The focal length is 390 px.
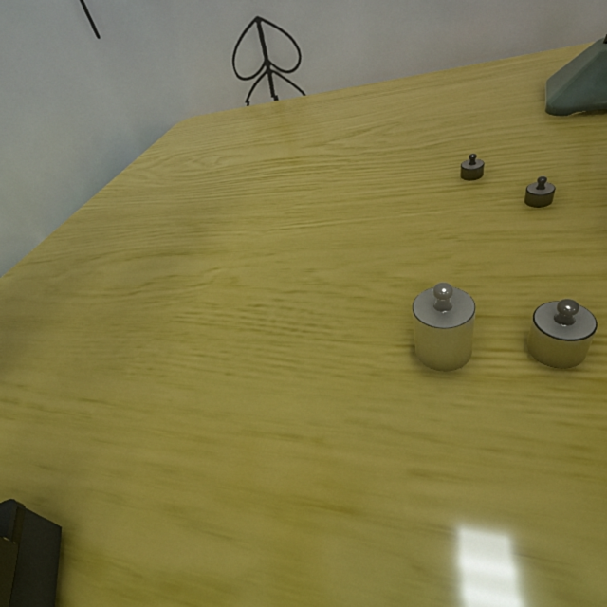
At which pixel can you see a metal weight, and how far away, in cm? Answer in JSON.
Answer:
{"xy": [544, 197], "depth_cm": 21.8}

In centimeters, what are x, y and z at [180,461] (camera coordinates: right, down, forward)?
(-5.0, 6.5, 16.1)

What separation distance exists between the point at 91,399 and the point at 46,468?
3.5cm

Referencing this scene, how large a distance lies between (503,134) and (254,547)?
0.316 metres

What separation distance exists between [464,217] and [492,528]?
0.170 m

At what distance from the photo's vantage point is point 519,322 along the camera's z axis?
0.170 metres

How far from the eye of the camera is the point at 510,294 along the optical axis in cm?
18.3

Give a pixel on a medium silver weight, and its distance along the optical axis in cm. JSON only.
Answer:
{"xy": [560, 329], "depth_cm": 14.3}

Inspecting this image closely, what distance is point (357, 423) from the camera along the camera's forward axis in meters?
0.154

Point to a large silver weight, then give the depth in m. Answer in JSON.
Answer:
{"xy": [440, 315], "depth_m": 0.148}

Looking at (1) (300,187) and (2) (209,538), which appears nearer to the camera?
(2) (209,538)

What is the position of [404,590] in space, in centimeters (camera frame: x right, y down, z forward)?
(2.9, 8.3, 11.3)

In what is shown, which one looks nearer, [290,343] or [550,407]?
[550,407]

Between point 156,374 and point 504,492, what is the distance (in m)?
0.161

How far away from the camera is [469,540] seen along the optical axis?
11.8cm

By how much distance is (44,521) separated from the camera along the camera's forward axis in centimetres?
14.3

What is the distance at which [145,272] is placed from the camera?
0.276 metres

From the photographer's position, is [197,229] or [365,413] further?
[197,229]

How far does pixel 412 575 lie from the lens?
0.115 metres

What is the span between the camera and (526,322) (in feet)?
0.555
